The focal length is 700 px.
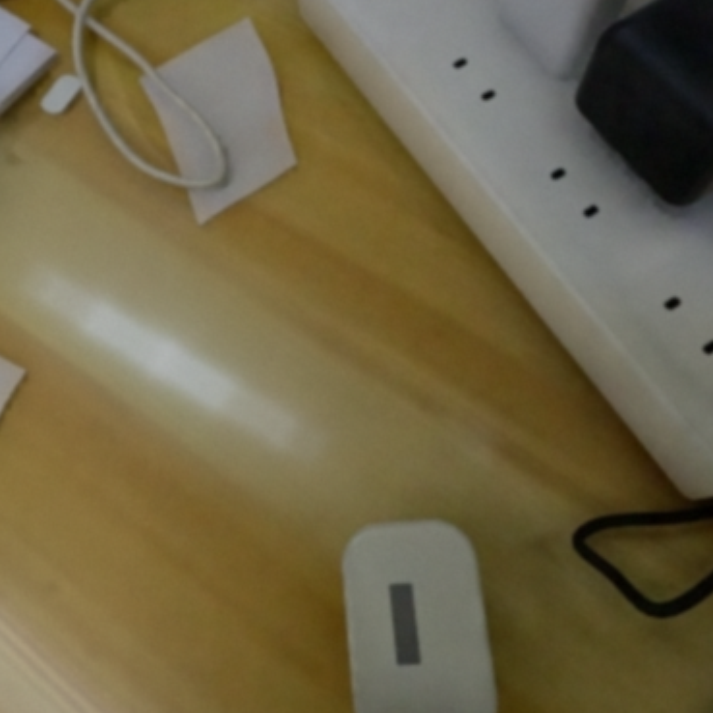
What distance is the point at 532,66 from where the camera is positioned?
0.609ft

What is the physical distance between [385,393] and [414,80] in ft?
0.278

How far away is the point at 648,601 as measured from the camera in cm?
15.4

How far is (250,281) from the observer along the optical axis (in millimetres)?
201

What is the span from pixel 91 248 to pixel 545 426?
140mm

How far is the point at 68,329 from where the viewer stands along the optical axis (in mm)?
197

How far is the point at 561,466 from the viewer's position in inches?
7.16

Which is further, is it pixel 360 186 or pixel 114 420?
pixel 360 186

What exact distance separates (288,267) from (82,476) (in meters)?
0.081

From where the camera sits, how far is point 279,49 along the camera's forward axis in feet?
0.743

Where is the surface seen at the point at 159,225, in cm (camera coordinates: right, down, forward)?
(-6.0, -4.0, 20.7)

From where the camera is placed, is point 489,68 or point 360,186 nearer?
point 489,68

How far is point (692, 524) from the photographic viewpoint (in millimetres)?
177

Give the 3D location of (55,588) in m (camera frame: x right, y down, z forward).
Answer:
(-0.076, 0.058, 0.176)

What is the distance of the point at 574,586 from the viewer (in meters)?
0.173

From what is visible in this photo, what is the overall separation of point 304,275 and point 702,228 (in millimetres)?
103
